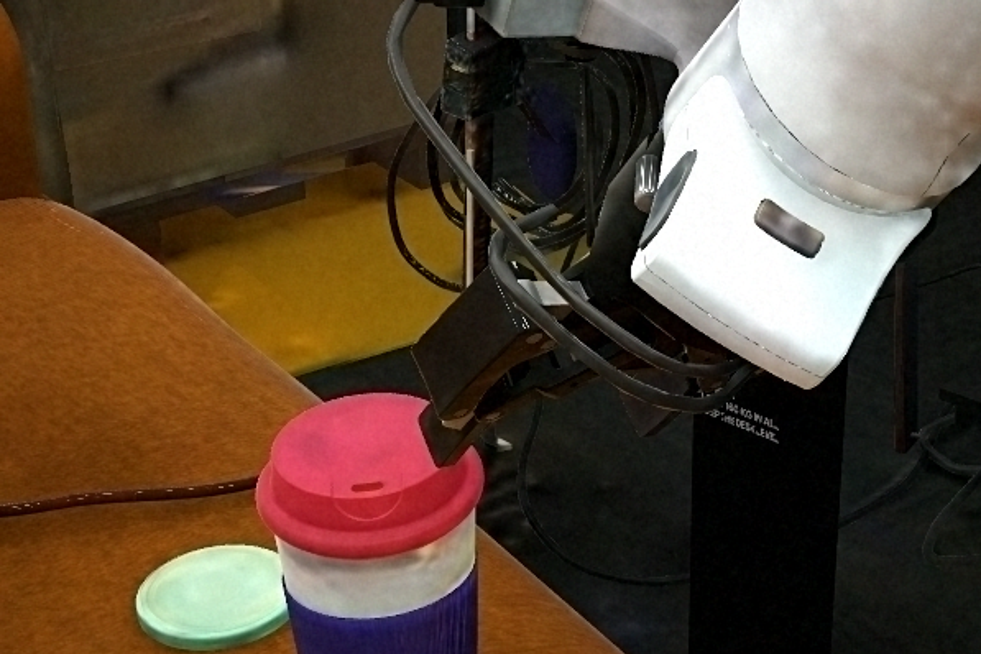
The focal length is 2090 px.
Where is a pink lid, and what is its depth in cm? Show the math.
Pixel: (319, 500)
Endpoints: (259, 476), (484, 476)
Size in pixels = 484 - 259 = 225 px
Physical size ≈ 9.6 cm
Depth = focal length · physical size / size in pixels = 2090 · 9.6 / 225 = 89.2 cm
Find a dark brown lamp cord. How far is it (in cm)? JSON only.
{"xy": [110, 498], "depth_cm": 115.1}
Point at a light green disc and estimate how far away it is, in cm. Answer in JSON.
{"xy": [184, 615], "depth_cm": 106.5}
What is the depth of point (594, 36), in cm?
65.9
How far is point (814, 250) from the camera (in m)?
0.600
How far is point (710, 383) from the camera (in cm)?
77.2
